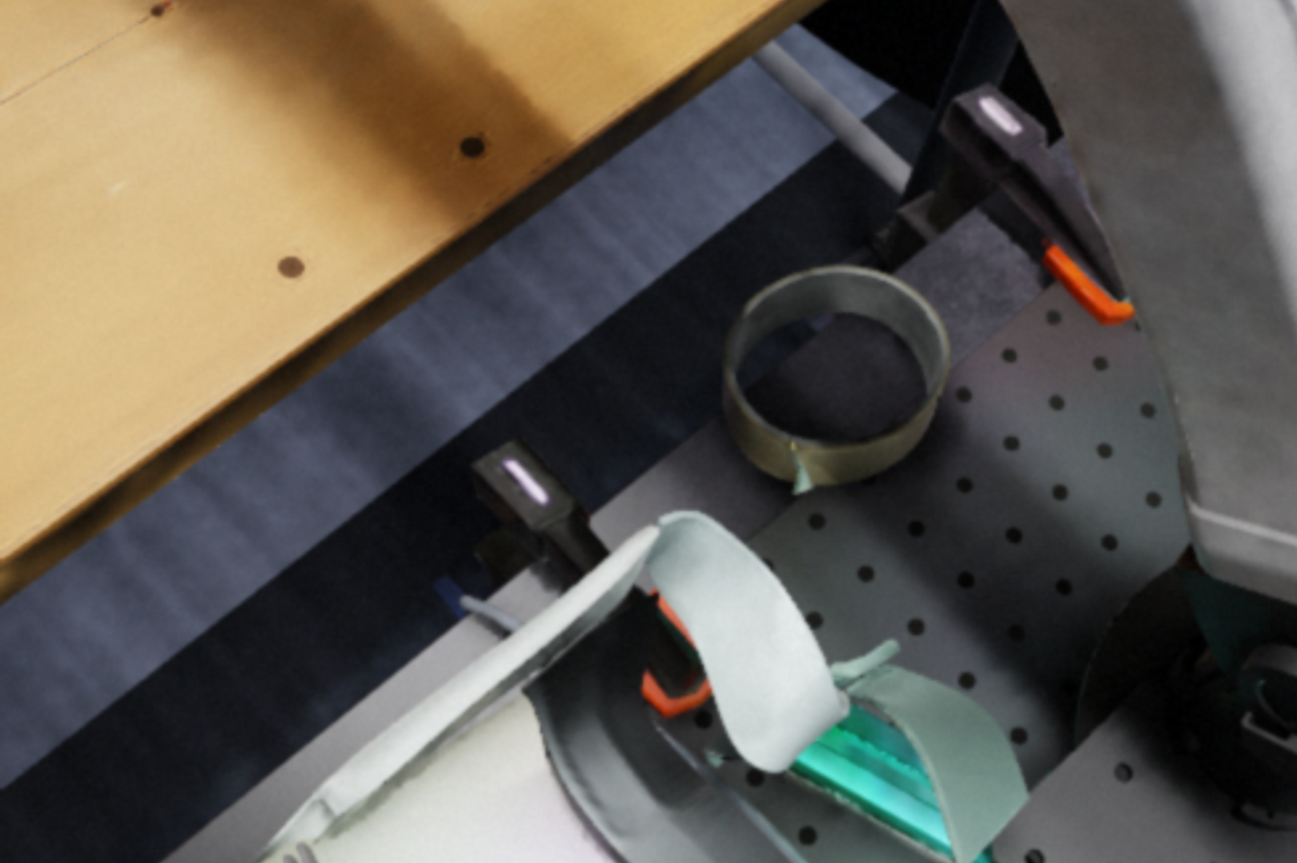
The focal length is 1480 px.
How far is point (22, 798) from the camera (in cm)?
122.5
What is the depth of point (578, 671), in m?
0.33
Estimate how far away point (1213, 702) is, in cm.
44.4
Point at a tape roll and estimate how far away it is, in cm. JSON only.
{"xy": [877, 448], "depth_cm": 51.4}
